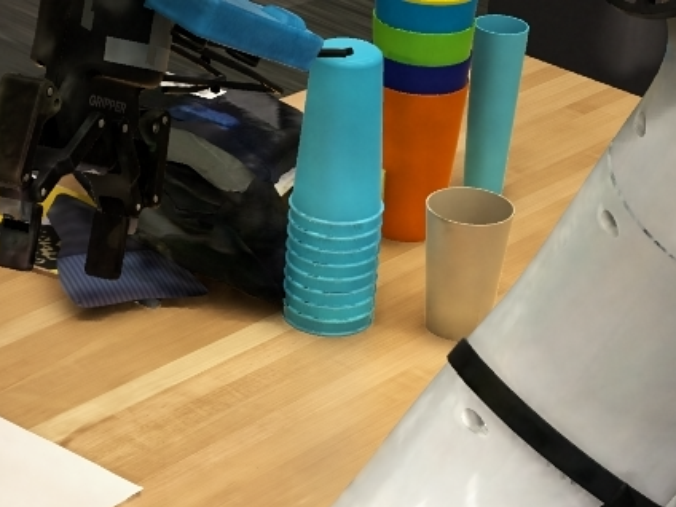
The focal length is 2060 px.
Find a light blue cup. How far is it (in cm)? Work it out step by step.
Location: (340, 106)
Edges: (336, 38), (336, 225)
Span in pixels = 225 − 38 = 187 px
True span ≈ 14.7 cm
Distance = focal length × true span / span in pixels = 2060 × 14.7 / 187 = 161.9 cm
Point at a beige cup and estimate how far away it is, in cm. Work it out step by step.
Location: (451, 273)
Edges: (425, 263), (503, 264)
Span in pixels = √((503 − 425)² + (264 − 263)²) = 78 px
True span ≈ 6.3 cm
Distance = focal length × true span / span in pixels = 2060 × 6.3 / 78 = 166.4 cm
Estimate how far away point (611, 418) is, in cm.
81.7
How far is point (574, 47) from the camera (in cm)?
248.4
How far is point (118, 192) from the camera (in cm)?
119.5
